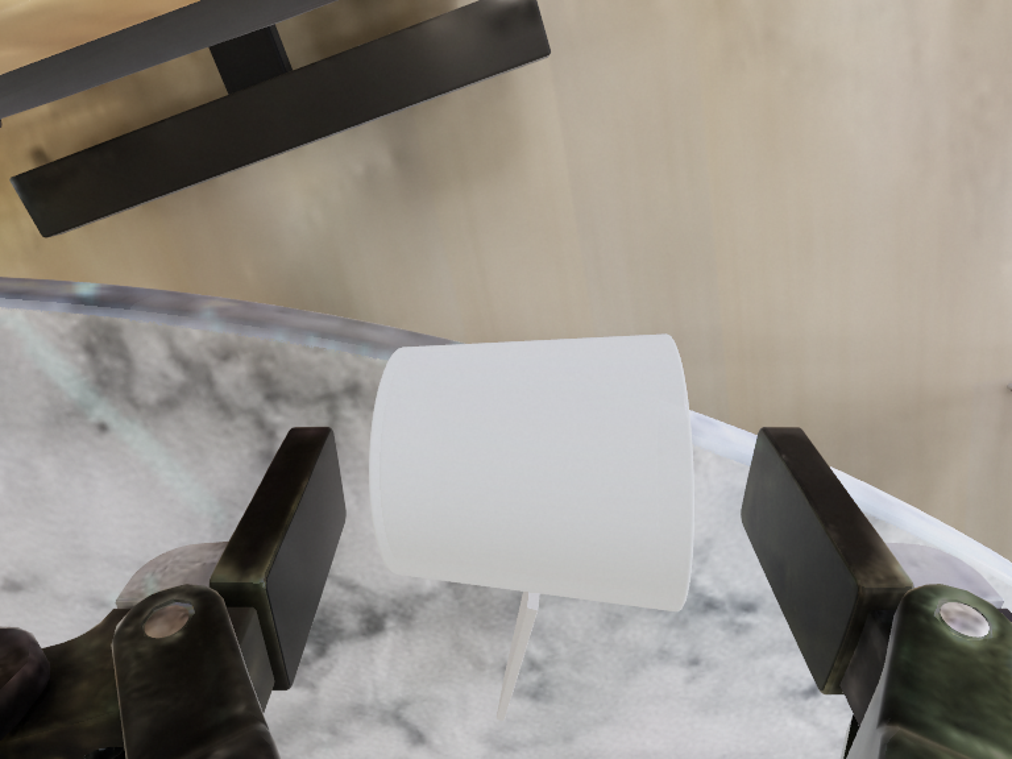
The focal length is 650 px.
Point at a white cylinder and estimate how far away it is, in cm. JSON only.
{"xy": [498, 424], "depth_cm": 10.3}
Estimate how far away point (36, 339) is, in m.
0.136
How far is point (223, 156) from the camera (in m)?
0.727
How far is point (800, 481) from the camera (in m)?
0.098
